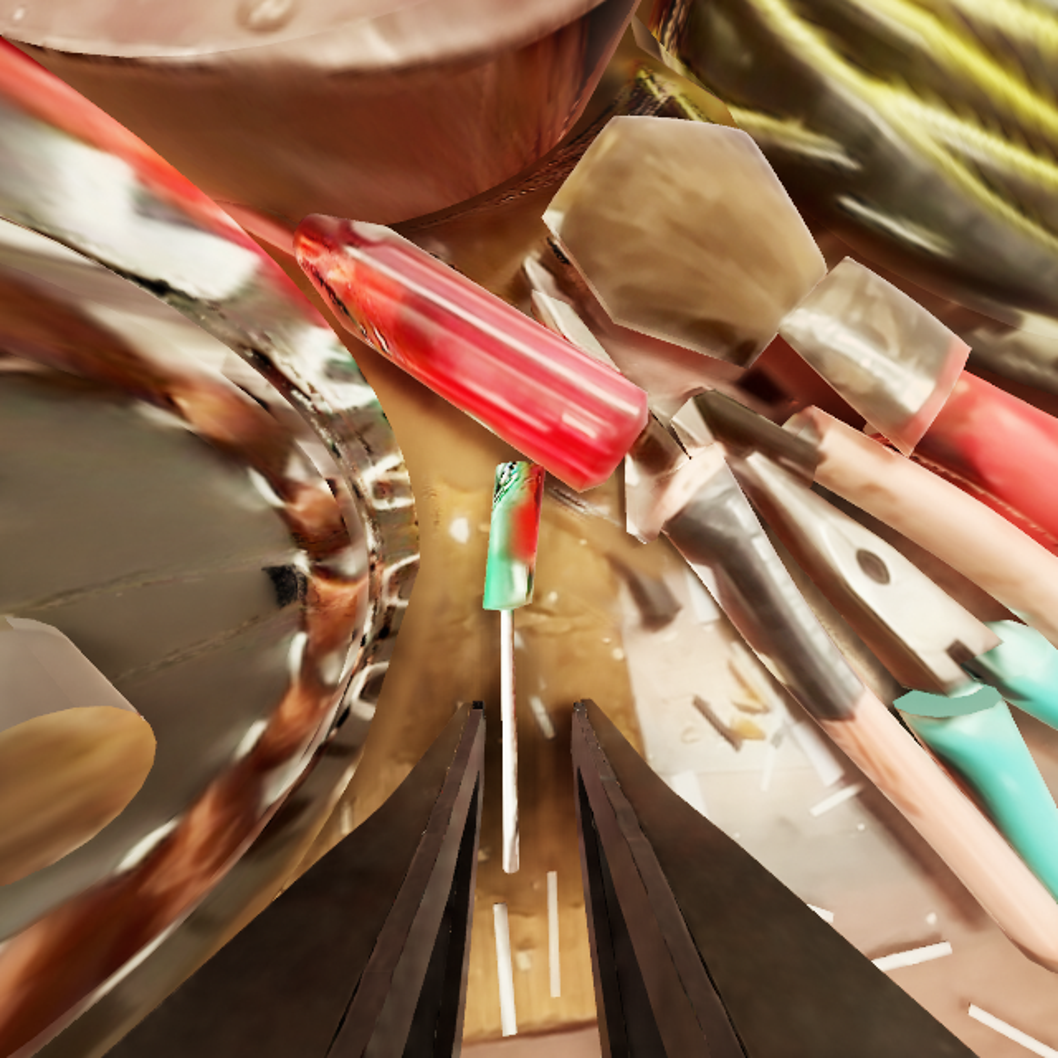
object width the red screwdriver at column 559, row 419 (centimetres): 2.7
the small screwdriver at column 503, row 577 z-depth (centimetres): 8.3
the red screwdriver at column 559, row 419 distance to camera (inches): 3.2
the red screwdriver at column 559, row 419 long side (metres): 0.099
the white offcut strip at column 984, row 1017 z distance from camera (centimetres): 8.5
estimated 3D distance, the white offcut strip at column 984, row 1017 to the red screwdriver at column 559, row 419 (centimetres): 16.8
